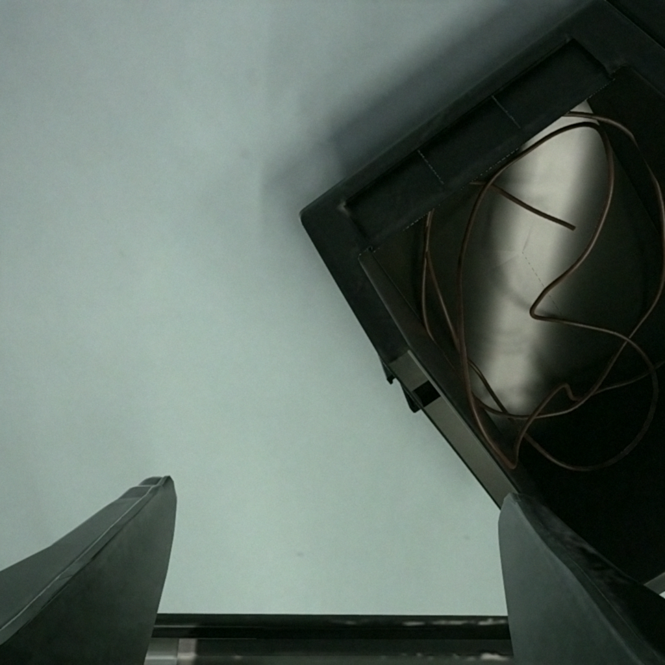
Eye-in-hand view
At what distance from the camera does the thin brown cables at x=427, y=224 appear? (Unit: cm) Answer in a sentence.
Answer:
It's 28.3 cm away.
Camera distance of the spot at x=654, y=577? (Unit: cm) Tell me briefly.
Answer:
Maybe 27.0 cm.
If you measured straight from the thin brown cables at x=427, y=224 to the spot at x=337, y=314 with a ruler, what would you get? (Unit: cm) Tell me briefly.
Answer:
5.3 cm or so.
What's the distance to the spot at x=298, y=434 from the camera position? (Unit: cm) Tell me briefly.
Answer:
Approximately 32.6 cm.
